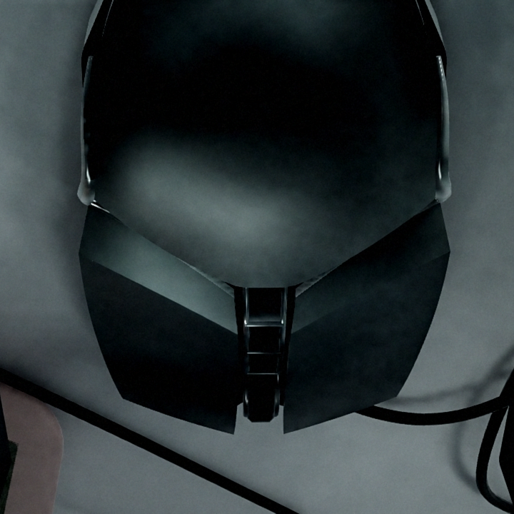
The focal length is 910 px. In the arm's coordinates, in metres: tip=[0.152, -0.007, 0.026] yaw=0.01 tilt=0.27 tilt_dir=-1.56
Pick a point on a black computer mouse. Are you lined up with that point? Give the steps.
Black computer mouse: pixel (330, 247)
Going straight down, the gripper lands at: (254, 267)
Gap right in the picture ≈ 0.012 m
Gap up in the picture ≈ 0.004 m
Picture right, in the arm's axes = (cos(yaw), sin(yaw)) = (cos(0.01), sin(0.01)) = (1.000, 0.010)
Picture up, in the arm's axes = (-sin(yaw), cos(yaw)) = (-0.010, 1.000)
Move = gap right · picture right + gap up · picture up = 0.012 · (1.000, 0.010) + 0.004 · (-0.010, 1.000) = (0.012, 0.004) m
New position = tip + move = (0.152, -0.007) + (0.012, 0.004) = (0.164, -0.003) m
Distance to move = √(0.012² + 0.004²) = 0.013 m
Lined up (within 0.02 m)? 0.013 < 0.02, so yes
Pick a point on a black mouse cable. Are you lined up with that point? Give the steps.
Black mouse cable: pixel (51, 397)
Going straight down, the gripper lands at: (254, 267)
Gap right in the picture ≈ -0.050 m
Gap up in the picture ≈ -0.080 m
Picture right, in the arm's axes = (cos(yaw), sin(yaw)) = (cos(0.01), sin(0.01)) = (1.000, 0.010)
Picture up, in the arm's axes = (-sin(yaw), cos(yaw)) = (-0.010, 1.000)
Move = gap right · picture right + gap up · picture up = -0.050 · (1.000, 0.010) + (-0.080) · (-0.010, 1.000) = (-0.049, -0.081) m
New position = tip + move = (0.152, -0.007) + (-0.049, -0.081) = (0.103, -0.088) m
Distance to move = √((-0.049)² + (-0.081)²) = 0.095 m
Lined up (within 0.02 m)? 0.095 ≥ 0.02, so no
